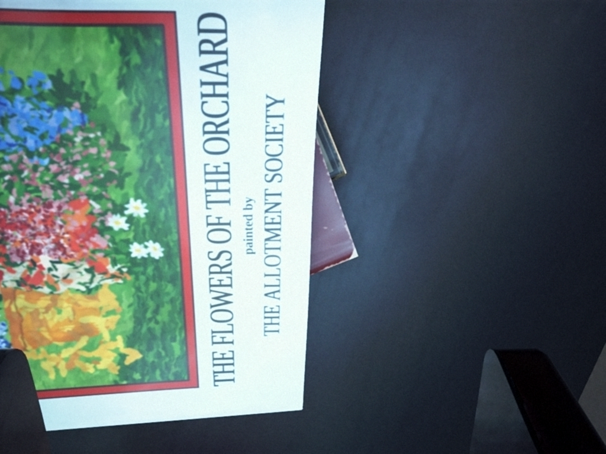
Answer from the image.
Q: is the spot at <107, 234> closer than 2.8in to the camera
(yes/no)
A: no
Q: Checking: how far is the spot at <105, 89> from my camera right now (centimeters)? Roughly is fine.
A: The camera is 13cm from the spot at <105, 89>.
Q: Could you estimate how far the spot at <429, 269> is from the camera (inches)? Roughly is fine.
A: The spot at <429, 269> sits about 9in away.
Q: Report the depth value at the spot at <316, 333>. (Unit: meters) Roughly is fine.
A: It's about 0.22m away.
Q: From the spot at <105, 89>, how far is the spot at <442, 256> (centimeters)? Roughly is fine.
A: That's roughly 14cm.
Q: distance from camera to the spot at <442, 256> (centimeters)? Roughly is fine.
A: Around 22cm.
